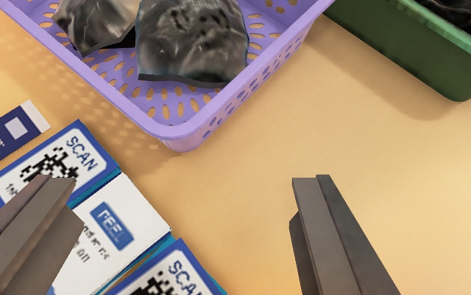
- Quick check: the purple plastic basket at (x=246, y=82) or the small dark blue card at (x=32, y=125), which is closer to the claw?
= purple plastic basket
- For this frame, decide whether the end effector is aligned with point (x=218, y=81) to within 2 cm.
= yes
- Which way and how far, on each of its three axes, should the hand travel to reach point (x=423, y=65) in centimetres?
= right 16.1, up 0.1, forward 18.2
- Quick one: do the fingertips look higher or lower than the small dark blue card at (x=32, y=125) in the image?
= lower
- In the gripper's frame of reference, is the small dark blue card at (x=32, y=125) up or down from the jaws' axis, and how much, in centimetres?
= down 3.9
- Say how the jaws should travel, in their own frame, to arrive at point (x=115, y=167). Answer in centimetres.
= left 6.5, down 5.3, forward 11.7
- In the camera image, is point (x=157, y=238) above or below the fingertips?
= below
